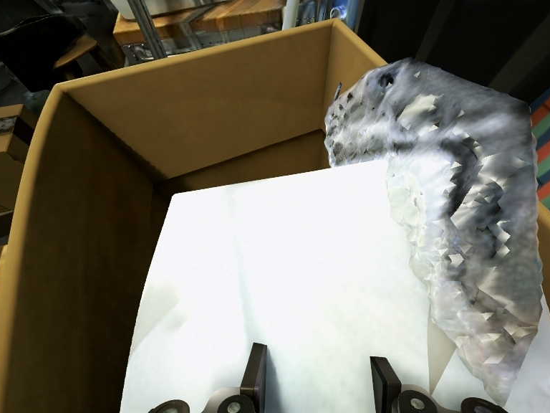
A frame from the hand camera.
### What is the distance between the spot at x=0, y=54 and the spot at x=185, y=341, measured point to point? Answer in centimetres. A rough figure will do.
Looks like 138 cm.

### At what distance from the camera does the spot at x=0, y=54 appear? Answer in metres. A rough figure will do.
That's 0.95 m.

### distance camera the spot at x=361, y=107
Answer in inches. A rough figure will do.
Somewhere near 6 in.

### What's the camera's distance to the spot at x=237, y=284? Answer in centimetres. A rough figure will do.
Its depth is about 13 cm.

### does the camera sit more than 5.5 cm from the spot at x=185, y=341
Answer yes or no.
Yes.

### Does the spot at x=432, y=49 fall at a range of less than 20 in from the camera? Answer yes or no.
Yes.

